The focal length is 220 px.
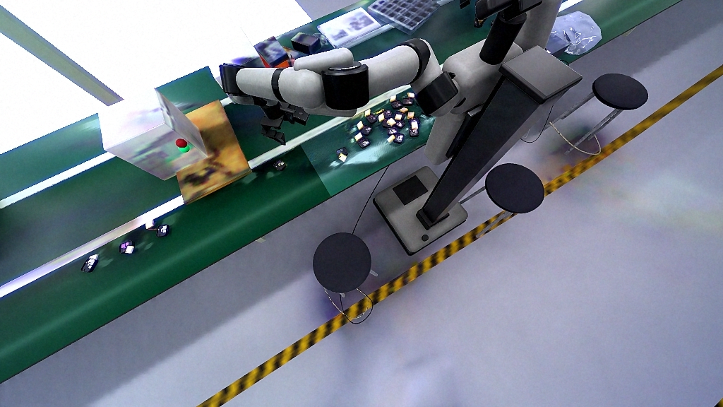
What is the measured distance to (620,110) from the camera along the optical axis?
59.05 inches

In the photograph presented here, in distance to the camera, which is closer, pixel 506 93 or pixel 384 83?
pixel 384 83

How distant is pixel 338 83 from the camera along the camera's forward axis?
1.223ft

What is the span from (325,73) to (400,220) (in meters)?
1.15

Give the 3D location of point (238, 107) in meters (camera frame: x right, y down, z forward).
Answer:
(-0.632, -0.494, 1.111)

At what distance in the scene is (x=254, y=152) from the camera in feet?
3.29

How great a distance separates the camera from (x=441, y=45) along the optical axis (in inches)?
46.89

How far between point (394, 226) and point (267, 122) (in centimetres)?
101.3

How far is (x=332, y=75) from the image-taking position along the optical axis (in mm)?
368

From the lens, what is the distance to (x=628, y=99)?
53.04 inches

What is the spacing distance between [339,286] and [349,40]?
1.35 metres

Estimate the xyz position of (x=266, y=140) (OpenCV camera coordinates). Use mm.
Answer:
(-452, -301, 1025)

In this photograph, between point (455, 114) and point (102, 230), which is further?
point (102, 230)

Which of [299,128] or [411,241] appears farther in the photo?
[411,241]

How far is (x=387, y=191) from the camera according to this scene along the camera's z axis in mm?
1507

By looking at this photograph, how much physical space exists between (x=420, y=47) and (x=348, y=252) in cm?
88.8

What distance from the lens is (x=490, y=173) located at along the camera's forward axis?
1.23 m

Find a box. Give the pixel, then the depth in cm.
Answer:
(272, 48), 112.9 cm
